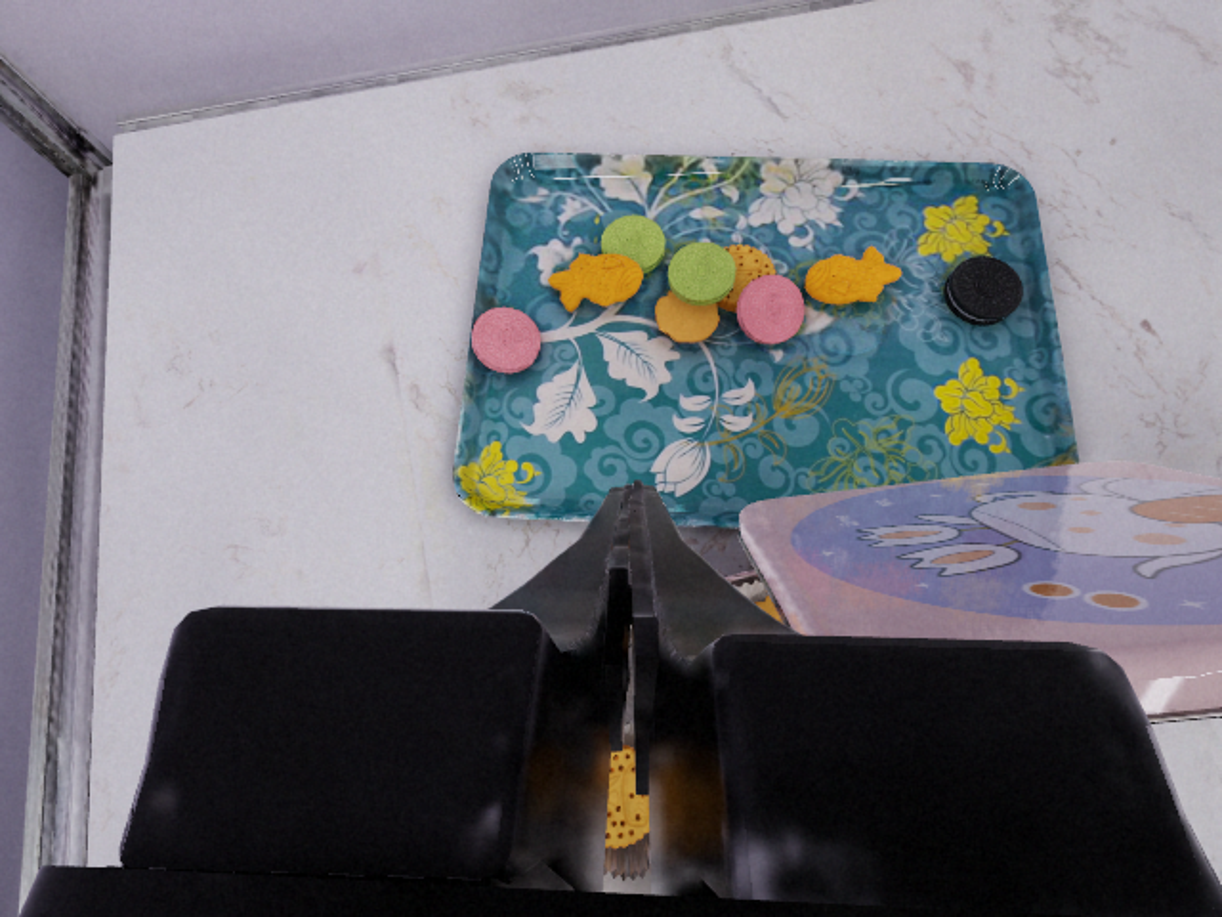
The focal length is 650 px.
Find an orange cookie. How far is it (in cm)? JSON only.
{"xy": [676, 318], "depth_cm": 42.6}
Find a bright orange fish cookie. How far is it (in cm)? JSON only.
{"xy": [621, 276], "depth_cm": 42.9}
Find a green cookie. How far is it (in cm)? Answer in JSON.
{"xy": [638, 230], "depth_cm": 44.9}
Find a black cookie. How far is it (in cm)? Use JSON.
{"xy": [976, 283], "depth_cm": 42.6}
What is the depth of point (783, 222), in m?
0.46
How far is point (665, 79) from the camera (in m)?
0.50
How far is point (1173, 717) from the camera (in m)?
0.13
